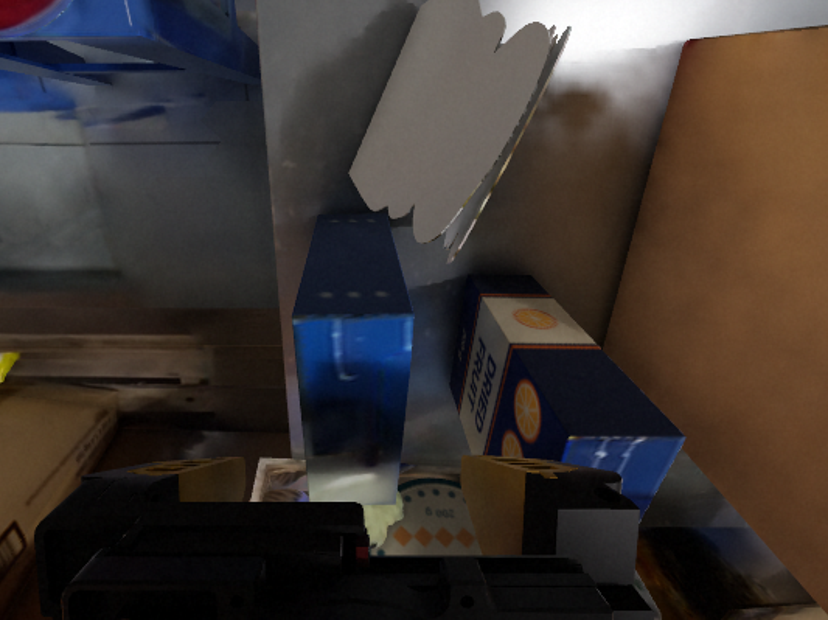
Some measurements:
| the white scalloped box at (x=473, y=80) distance along gripper axis | 1.4 cm |
| tool tip to the spot at (x=320, y=452) along axis | 2.8 cm |
| the white scalloped box at (x=473, y=80) vert. offset from the gripper axis, wrist cam | Up 16.3 cm |
| claw tip to the spot at (x=643, y=215) distance | 26.8 cm |
| sideways and up-down fingertip shift to the spot at (x=676, y=86) | Right 19.8 cm, then up 19.7 cm |
